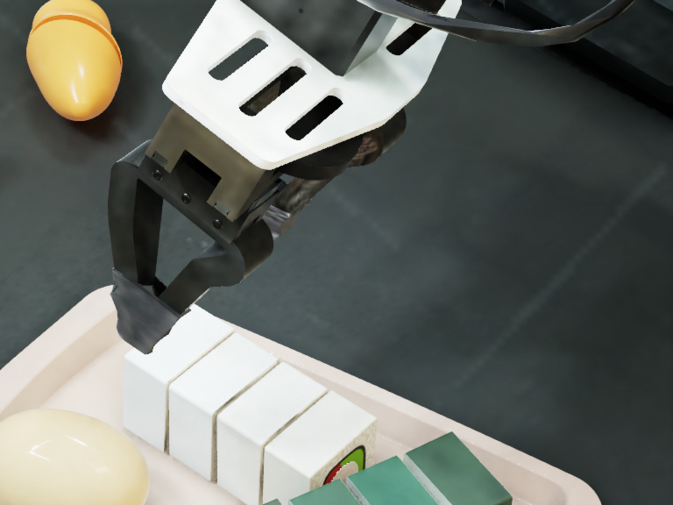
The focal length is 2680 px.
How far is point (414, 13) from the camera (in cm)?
77.1
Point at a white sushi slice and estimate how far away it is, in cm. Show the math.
Location: (270, 394)
Edges: (222, 488), (293, 368)
Span in the image = √((293 − 222)² + (488 − 368)²) = 139 px
True span ≈ 5.0 cm
Distance = focal length × true span ÷ span in the image = 2680 × 5.0 ÷ 139 = 96.4 cm
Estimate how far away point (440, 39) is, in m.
0.885
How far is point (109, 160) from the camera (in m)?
1.094
